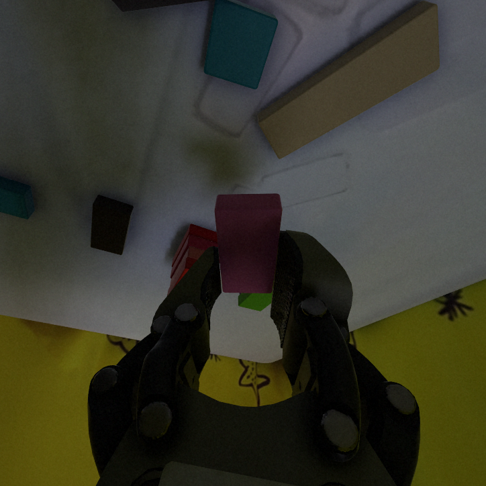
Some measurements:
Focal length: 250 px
How broad is the beige block located at (299, 124) in cm? -> ~3.2 centimetres
